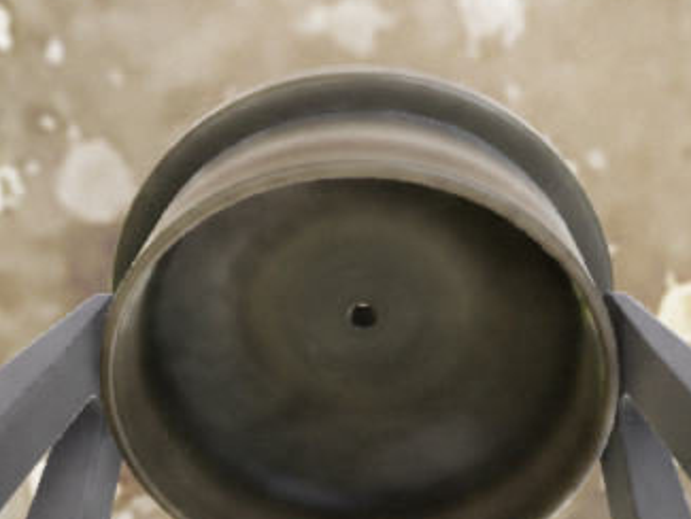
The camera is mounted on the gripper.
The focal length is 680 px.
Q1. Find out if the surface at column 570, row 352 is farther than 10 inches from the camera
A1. No

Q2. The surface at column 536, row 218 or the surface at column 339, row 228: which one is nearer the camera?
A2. surface at column 536, row 218

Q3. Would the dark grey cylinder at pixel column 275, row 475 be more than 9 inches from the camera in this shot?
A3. No

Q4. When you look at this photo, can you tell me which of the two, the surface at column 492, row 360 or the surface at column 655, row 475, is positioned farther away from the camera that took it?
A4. surface at column 492, row 360

